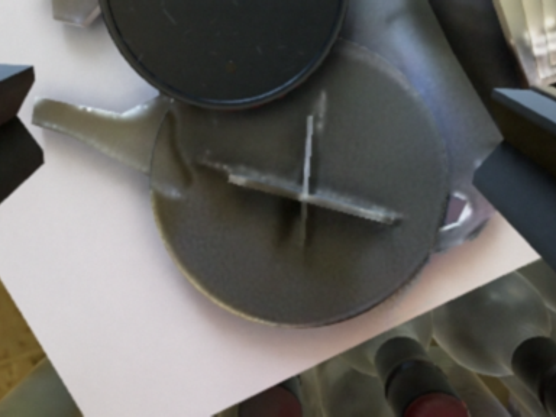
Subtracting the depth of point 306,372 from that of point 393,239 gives -23.1 centimeters.
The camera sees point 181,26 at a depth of 16.2 centimeters.
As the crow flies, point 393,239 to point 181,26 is 9.5 centimeters.
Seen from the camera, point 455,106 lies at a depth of 18.2 centimeters.
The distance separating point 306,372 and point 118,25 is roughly 31.9 centimeters.
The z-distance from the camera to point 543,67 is 17.6 centimeters.
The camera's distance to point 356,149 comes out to 18.2 centimeters.
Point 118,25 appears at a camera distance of 16.0 centimeters.
